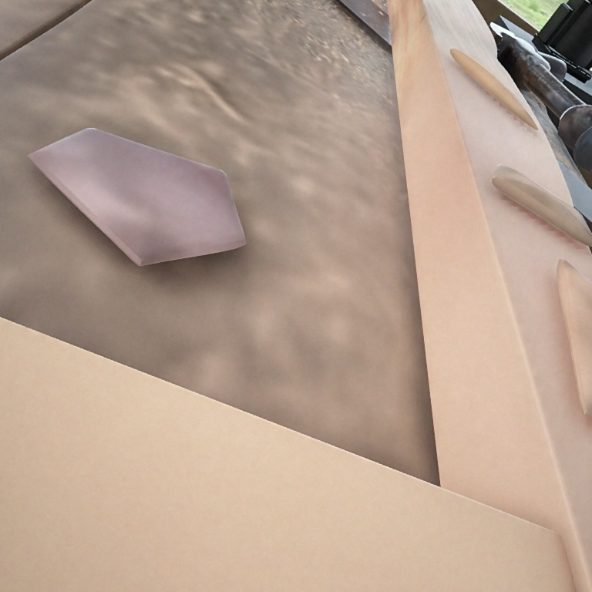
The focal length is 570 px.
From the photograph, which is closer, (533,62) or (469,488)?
(469,488)

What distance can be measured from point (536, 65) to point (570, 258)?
1.157 ft

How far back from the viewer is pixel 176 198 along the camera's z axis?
14.3cm

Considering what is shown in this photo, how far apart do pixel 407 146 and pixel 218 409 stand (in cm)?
19.7

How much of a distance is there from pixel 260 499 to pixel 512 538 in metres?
0.043

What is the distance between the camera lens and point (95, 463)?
6.6cm

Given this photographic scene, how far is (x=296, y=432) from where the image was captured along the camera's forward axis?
0.083 m

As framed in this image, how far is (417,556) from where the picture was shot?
0.079 meters

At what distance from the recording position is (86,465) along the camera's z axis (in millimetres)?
65

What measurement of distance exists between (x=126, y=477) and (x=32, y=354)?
0.064ft

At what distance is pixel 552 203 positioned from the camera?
17.7 centimetres

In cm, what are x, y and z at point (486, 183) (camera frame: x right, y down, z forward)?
(6.0, -3.6, 18.1)

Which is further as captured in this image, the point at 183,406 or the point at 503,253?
the point at 503,253

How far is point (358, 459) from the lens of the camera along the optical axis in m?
0.085

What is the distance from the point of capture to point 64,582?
5.7cm

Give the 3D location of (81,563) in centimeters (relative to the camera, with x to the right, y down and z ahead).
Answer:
(-2.2, 2.7, 5.8)

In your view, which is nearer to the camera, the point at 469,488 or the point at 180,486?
the point at 180,486
